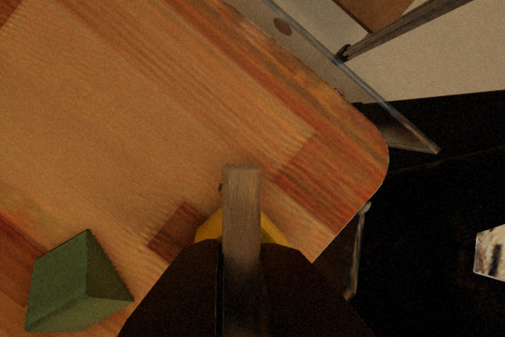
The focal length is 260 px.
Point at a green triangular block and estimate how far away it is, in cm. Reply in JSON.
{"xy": [80, 279], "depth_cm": 10.2}
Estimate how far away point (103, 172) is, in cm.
11.5
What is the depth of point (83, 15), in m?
0.11
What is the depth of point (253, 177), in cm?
6.6
